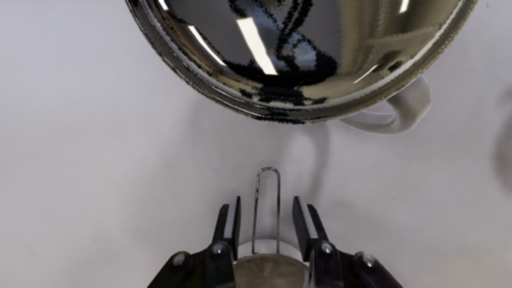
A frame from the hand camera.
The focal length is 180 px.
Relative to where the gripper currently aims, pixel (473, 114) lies 17.1 cm right and 6.0 cm up.
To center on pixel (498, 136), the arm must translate right.
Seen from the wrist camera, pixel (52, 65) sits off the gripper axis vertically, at 9.7 cm up.
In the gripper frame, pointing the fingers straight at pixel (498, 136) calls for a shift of 19.6 cm right and 4.3 cm up.
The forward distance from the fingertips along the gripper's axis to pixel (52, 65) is 5.1 cm.
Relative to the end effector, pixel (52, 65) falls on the left.
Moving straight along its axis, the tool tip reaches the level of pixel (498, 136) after 3.3 cm.
